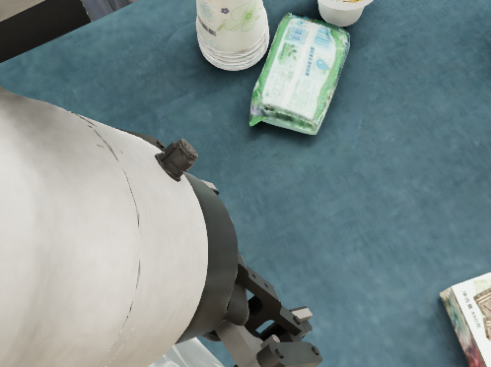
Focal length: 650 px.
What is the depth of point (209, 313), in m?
0.248
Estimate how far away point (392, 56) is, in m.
0.680
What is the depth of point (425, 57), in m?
0.680
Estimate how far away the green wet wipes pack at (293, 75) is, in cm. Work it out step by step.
Real size ≈ 7.5 cm
Endpoints: (264, 65), (335, 89)
Size in pixels = sqrt((335 - 264)^2 + (89 - 65)^2) = 75 px
Depth = focal length * real size / size in pixels = 650 * 7.5 / 75 = 65.0 cm
